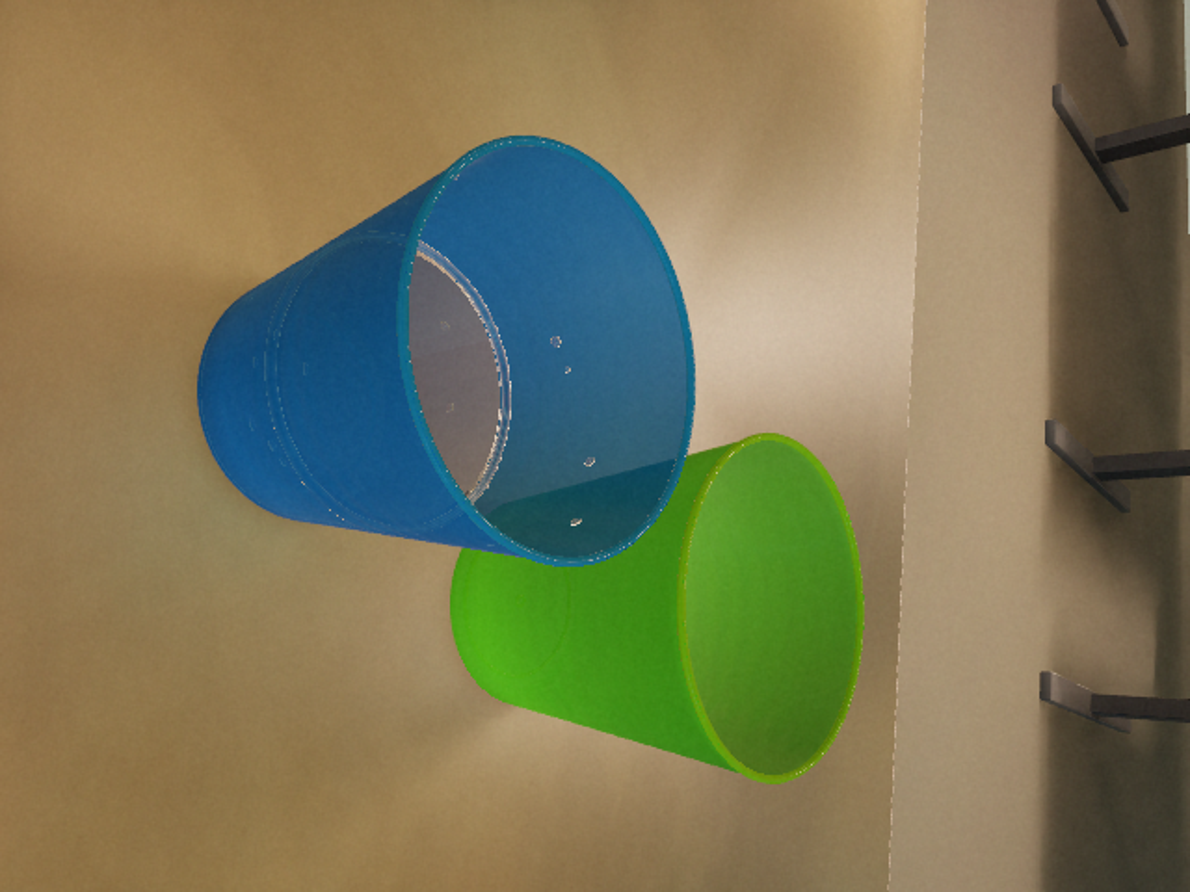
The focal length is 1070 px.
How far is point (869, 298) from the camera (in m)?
0.461
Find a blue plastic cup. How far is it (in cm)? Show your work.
Pixel: (469, 374)
Edge pixels: (282, 518), (674, 269)
Size in the image = sqrt((674 - 282)^2 + (518 - 269)^2) = 464 px
True size ≈ 9.3 cm
Distance = focal length * true size / size in the image = 1070 * 9.3 / 464 = 21.4 cm
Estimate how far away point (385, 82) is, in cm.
26.7
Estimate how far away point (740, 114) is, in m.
0.394
